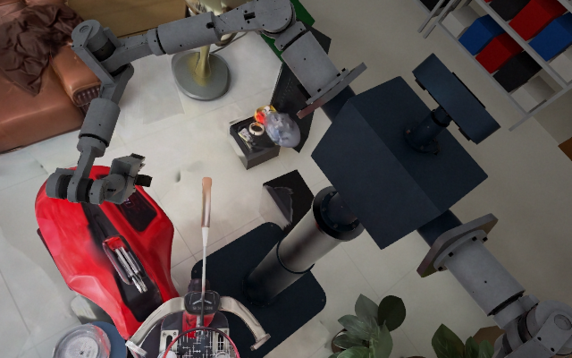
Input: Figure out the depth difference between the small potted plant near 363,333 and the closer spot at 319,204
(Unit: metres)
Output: 0.741
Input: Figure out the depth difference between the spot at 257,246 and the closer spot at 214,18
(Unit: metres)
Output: 1.197
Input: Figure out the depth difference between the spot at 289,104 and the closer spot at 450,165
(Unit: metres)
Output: 1.781
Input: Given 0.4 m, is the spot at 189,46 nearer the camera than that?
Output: No.
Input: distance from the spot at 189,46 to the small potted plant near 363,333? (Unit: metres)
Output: 1.527
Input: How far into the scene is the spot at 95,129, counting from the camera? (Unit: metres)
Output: 0.734
